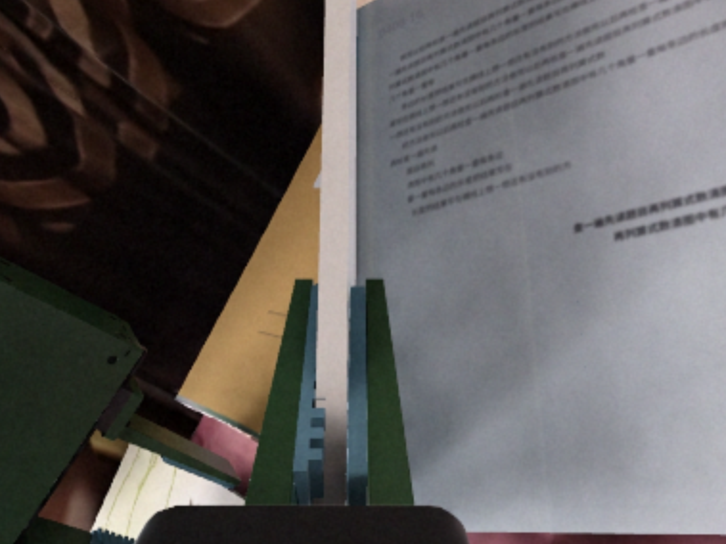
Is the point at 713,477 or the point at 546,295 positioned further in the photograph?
the point at 546,295

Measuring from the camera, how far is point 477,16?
0.311 m

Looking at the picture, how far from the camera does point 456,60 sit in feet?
1.021

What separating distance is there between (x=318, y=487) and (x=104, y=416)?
0.248 meters

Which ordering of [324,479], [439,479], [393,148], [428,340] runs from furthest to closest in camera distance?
[393,148] > [428,340] > [439,479] > [324,479]

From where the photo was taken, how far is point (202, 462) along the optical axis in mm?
355

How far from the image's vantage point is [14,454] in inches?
11.71

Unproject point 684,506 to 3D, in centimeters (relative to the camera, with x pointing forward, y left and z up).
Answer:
(20.5, -9.8, -7.1)

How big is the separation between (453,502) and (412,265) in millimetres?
100

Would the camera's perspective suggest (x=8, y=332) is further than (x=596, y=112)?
Yes

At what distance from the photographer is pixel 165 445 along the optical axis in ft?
1.122

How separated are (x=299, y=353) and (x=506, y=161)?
0.189 metres

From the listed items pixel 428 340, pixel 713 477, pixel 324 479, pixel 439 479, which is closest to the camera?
pixel 324 479

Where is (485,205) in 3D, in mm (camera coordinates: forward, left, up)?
(279, -51, 28)

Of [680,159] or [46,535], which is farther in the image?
[46,535]

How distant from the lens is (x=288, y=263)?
16.74 inches

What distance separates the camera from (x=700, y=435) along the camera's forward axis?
8.17 inches

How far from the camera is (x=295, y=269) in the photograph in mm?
416

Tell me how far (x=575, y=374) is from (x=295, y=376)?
15.5 cm

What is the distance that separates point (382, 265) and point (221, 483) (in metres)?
0.158

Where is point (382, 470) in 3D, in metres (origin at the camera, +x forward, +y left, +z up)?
(0.093, -0.003, -0.028)

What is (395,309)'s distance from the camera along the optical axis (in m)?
0.292

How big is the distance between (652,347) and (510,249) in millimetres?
66
